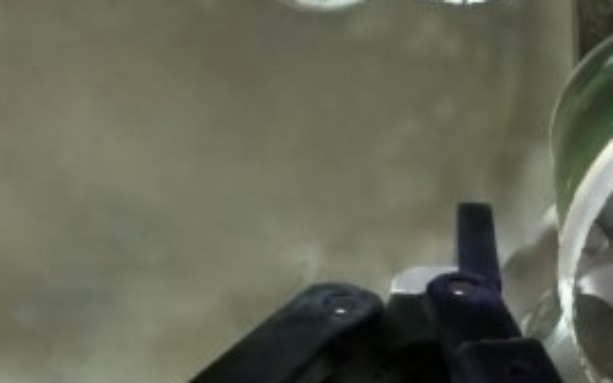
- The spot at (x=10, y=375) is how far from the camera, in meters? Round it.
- Estimated at 0.40 m.
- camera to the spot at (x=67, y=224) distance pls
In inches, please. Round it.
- Estimated at 17 in.
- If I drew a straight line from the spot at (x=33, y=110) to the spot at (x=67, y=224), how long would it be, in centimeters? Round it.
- 6 cm or so.
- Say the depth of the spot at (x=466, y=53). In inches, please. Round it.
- It's roughly 15 in from the lens.
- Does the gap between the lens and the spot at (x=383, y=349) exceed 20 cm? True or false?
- false
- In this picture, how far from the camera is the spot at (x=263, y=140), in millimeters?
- Roughly 415 mm from the viewpoint.
